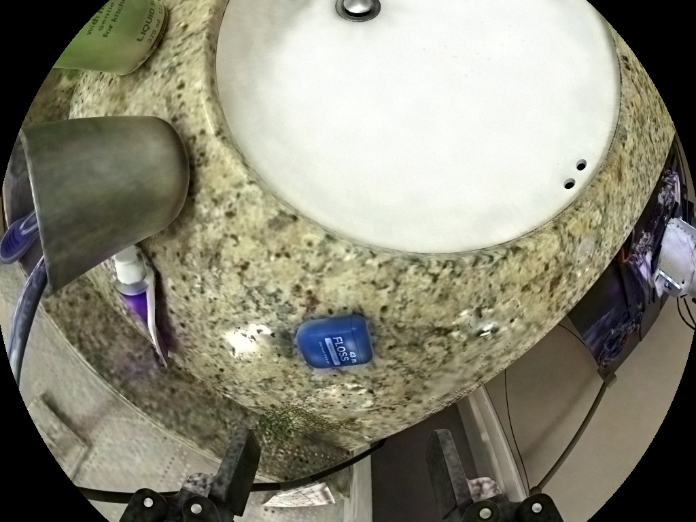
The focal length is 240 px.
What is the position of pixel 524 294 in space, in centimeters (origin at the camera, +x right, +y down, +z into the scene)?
(14.8, 2.8, 16.6)

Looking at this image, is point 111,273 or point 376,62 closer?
point 111,273

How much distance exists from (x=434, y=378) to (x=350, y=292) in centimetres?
13.0

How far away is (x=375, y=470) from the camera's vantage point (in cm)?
123.8

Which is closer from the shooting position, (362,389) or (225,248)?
(225,248)

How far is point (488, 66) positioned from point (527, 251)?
0.749 ft

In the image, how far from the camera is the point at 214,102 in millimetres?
119

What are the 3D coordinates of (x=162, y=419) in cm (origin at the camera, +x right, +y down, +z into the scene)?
(-18.4, 15.7, 15.6)

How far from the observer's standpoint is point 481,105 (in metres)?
0.206

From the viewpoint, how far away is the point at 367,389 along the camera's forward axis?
21.3cm

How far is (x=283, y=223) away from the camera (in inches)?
5.80

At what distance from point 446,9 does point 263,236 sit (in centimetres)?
34.8

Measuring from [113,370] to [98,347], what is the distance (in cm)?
3.0

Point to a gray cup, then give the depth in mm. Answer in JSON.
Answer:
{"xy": [88, 206], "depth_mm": 56}

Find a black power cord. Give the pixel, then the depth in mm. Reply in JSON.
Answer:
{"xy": [296, 498], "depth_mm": 154}

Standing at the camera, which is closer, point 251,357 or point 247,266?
point 247,266

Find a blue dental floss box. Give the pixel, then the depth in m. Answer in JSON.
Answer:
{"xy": [332, 342], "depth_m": 0.163}

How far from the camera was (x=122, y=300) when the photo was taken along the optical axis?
182 mm

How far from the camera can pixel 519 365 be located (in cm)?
97.1

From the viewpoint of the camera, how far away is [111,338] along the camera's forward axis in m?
0.165
